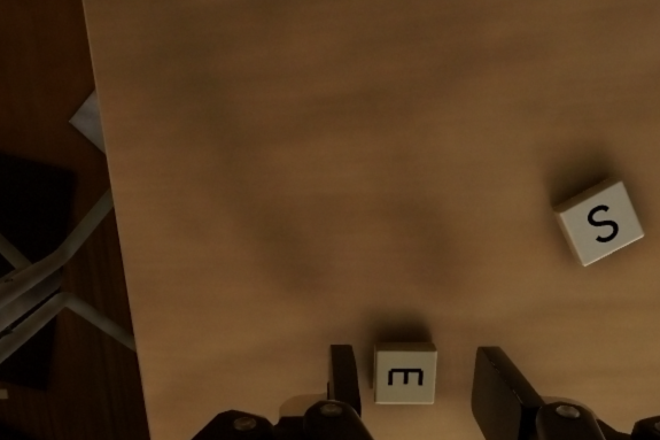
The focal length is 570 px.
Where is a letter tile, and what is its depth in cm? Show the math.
Location: (409, 380)
Endpoints: (374, 372), (436, 372)
Span in pixels = 436 - 374 = 62 px
True span ≈ 1.9 cm
Distance from the camera = focal length * true span / span in pixels = 570 * 1.9 / 62 = 17.5 cm
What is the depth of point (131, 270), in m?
0.177
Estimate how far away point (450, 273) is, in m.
0.176
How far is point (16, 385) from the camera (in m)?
1.017
